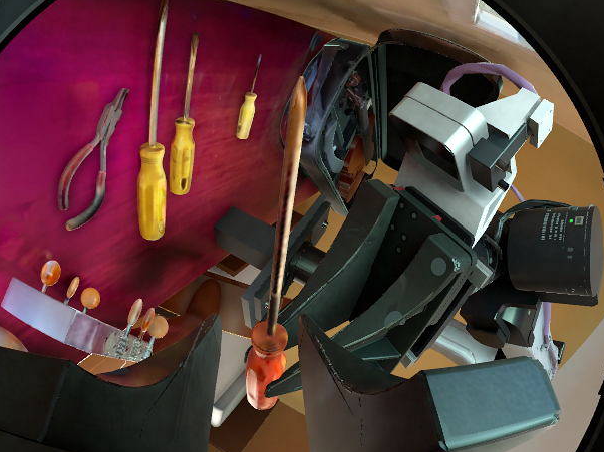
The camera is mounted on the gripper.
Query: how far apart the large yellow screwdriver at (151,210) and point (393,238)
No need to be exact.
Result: Around 27 cm.
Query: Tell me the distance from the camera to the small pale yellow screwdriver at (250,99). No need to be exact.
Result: Around 45 cm.
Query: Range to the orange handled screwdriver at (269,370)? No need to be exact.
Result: Around 16 cm.
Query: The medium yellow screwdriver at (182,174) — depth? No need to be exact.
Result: Around 38 cm.
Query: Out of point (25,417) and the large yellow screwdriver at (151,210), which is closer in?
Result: Point (25,417).
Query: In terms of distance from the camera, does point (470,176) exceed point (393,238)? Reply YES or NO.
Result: NO.
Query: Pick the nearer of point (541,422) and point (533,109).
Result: Point (541,422).
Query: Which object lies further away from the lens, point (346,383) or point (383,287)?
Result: Point (383,287).
